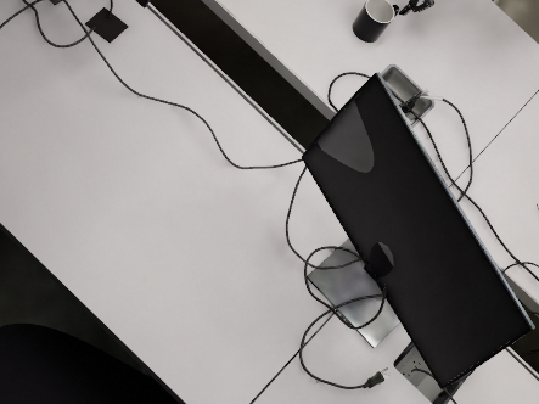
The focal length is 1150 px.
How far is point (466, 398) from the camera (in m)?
2.684
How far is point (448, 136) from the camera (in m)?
3.008
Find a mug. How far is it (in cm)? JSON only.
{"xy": [371, 32], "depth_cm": 300.3}
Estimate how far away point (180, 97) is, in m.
2.756
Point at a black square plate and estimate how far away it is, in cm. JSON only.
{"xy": [111, 33], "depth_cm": 276.0}
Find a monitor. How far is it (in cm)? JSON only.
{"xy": [383, 162], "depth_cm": 240.2}
